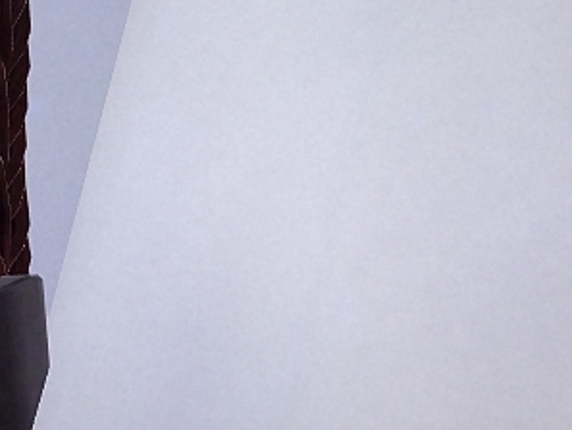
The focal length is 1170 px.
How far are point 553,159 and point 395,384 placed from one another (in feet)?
0.60

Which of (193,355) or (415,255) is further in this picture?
(193,355)

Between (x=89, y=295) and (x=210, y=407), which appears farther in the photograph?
(x=89, y=295)

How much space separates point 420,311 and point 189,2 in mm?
556

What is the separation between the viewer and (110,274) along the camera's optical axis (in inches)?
47.36

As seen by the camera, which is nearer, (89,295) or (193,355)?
(193,355)

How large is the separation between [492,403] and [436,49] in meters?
0.26

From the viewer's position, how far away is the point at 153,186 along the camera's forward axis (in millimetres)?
1160

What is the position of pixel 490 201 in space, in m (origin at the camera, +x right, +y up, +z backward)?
(0.124, 0.008, -0.706)

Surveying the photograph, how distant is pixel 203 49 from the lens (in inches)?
44.52

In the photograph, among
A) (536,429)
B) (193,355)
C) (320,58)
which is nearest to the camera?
(536,429)

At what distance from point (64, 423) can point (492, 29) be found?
2.250 feet

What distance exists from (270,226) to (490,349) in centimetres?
29.9

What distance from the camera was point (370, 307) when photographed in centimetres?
78.9

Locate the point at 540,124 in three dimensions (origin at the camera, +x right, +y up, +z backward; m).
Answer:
(0.149, 0.053, -0.682)

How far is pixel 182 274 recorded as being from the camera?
1.06m

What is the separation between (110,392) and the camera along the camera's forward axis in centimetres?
113.4

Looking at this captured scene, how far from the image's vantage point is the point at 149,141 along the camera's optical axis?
3.921ft

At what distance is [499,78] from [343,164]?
0.558 ft

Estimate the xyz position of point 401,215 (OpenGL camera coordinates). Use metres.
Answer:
(0.078, 0.000, -0.783)

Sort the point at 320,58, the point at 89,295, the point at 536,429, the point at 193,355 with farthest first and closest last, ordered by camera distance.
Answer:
the point at 89,295 → the point at 193,355 → the point at 320,58 → the point at 536,429

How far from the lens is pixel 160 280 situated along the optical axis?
3.587 ft

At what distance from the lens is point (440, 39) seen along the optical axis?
79.0 cm
